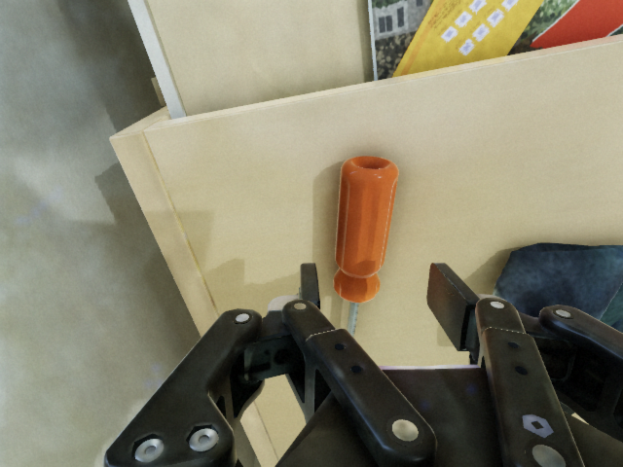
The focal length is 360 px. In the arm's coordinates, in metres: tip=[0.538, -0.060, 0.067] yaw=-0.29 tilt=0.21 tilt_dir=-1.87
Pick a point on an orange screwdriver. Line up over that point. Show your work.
Orange screwdriver: at (355, 279)
Where the gripper would land: (361, 244)
Gap right in the image ≈ -0.001 m
Gap up in the image ≈ -0.027 m
Image right, in the arm's axes = (cos(yaw), sin(yaw)) = (cos(-0.29), sin(-0.29)) = (0.958, -0.286)
Image up, in the arm's axes = (-sin(yaw), cos(yaw)) = (0.286, 0.958)
Move = gap right × image right + gap up × image up = -0.001 × (0.958, -0.286) + (-0.027) × (0.286, 0.958) = (-0.009, -0.026) m
New position = tip + move = (0.538, -0.060) + (-0.009, -0.026) = (0.529, -0.086) m
Distance to move = √((-0.009)² + (-0.026)²) = 0.028 m
Lined up already (within 0.02 m)? 0.028 ≥ 0.02, so no
